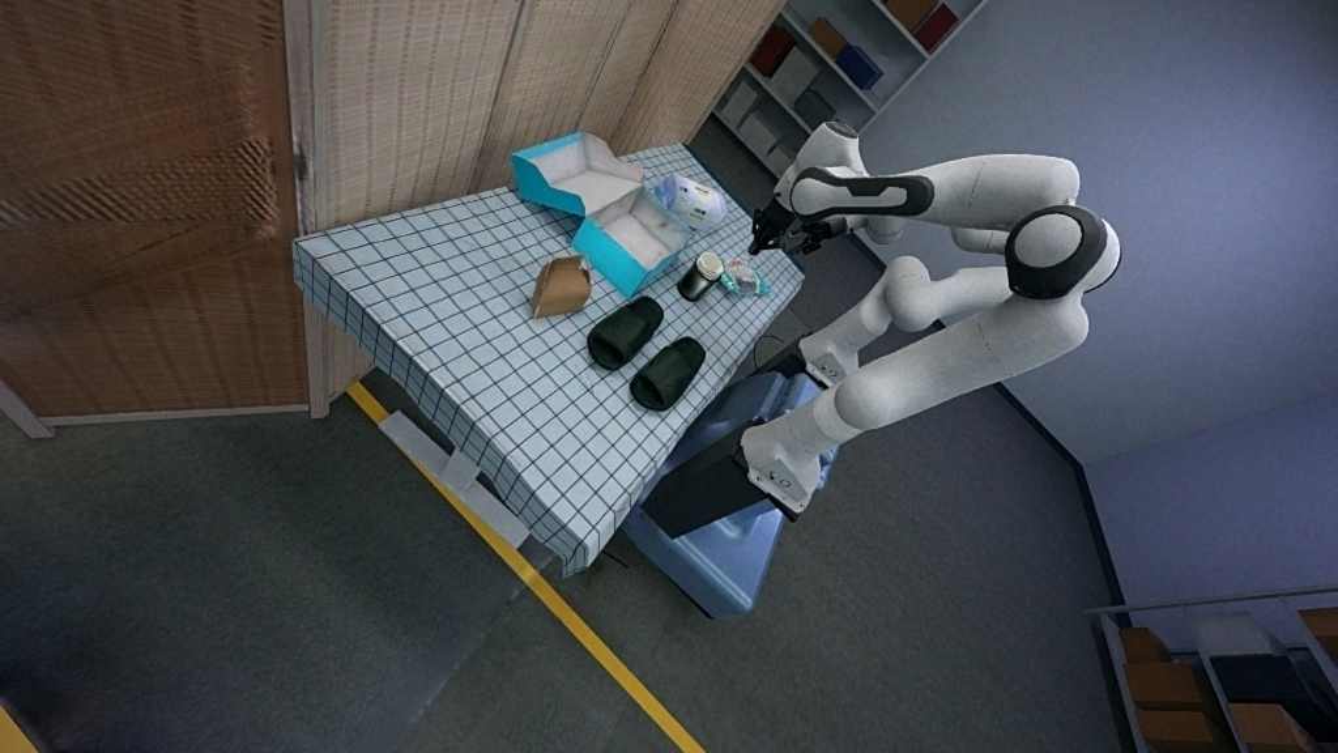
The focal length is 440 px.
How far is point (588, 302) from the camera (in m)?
1.02
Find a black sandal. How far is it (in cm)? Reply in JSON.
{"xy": [629, 326], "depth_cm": 96.2}
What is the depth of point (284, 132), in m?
0.64
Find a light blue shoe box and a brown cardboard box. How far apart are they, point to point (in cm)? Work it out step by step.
Light blue shoe box: pixel (576, 166), depth: about 122.0 cm
Brown cardboard box: pixel (549, 297), depth: about 88.1 cm
Offset in the image plane: about 42.0 cm
Depth offset = 122.0 - 88.1 = 33.9 cm
Distance = sqrt(offset in the image plane^2 + depth offset^2) = sqrt(42.0^2 + 33.9^2) = 54.0 cm
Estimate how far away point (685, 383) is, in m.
0.99
